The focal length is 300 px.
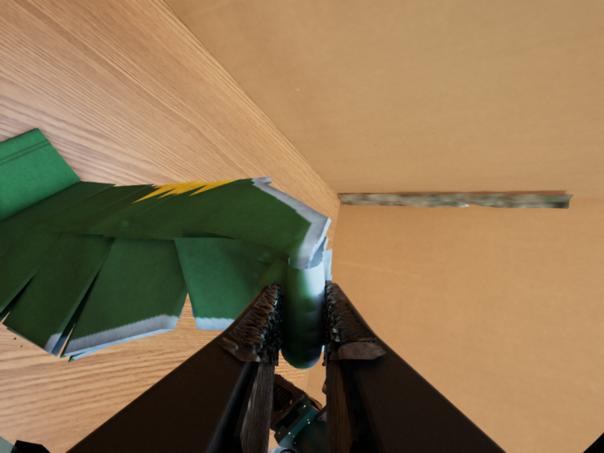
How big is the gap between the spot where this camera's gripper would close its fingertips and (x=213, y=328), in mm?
66

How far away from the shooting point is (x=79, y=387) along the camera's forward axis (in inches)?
15.58

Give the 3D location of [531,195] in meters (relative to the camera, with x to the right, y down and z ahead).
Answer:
(0.577, -0.078, 0.746)

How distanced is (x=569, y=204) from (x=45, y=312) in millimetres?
998

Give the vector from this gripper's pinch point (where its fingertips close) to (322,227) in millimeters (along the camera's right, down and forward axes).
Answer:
(8, -24, 23)

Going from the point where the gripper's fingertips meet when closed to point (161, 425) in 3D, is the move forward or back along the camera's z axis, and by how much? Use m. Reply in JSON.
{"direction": "back", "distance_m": 0.063}

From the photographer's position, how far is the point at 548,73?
0.438 meters

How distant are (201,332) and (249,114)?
46.0 centimetres

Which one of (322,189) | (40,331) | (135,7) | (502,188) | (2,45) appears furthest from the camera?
(322,189)

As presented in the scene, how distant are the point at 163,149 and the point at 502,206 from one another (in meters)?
0.835

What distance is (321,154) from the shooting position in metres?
0.810

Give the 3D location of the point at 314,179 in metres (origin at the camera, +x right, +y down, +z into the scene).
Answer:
(0.039, -0.142, 0.900)

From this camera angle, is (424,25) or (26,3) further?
(424,25)

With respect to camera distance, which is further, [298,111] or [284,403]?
[298,111]

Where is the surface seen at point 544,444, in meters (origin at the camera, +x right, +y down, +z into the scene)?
(0.520, 0.467, 0.635)

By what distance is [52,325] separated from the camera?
0.581ft

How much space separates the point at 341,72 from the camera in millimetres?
522

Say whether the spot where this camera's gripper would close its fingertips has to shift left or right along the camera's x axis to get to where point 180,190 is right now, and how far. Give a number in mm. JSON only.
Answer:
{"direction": "left", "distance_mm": 101}

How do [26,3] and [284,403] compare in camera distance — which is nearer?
[26,3]

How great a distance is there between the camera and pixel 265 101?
2.124ft

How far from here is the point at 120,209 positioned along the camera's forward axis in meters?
0.241

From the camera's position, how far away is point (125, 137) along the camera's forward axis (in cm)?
42.9

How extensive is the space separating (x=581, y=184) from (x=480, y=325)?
0.401 m

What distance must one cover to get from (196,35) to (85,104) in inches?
9.46

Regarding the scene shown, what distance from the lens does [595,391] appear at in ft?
2.040

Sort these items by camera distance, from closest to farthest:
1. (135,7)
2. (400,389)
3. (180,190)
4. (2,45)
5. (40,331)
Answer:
1. (400,389)
2. (40,331)
3. (180,190)
4. (2,45)
5. (135,7)

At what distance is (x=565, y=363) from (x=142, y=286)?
876 millimetres
